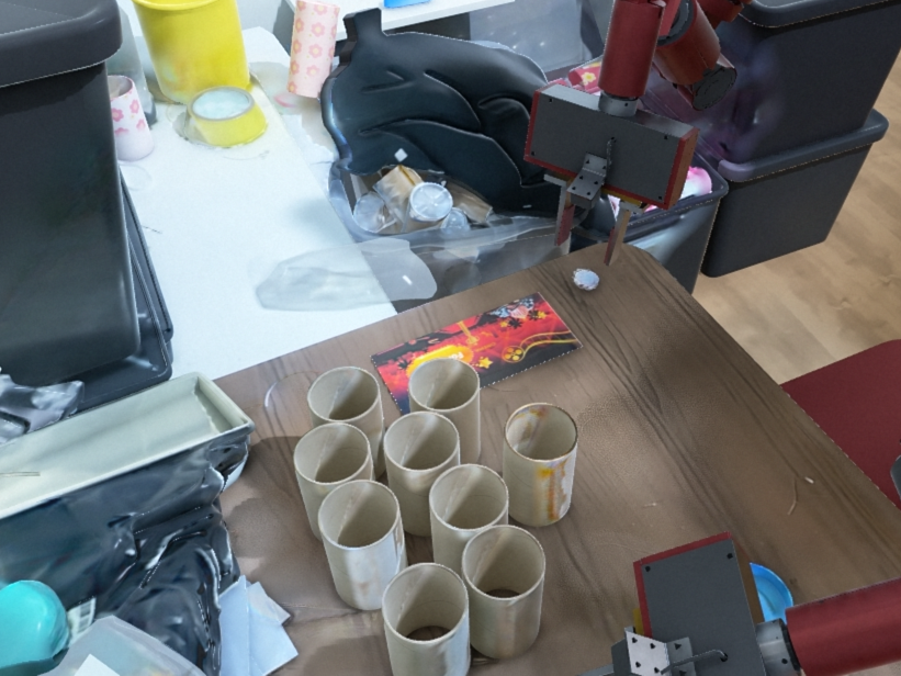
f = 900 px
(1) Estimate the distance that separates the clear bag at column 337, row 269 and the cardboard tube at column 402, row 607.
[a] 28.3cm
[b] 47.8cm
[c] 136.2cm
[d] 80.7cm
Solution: b
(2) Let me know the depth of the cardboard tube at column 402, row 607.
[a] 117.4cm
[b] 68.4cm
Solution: b
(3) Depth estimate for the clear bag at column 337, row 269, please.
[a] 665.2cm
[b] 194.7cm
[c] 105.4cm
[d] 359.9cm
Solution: c
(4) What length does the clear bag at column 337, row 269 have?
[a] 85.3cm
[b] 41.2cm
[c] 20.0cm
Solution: c
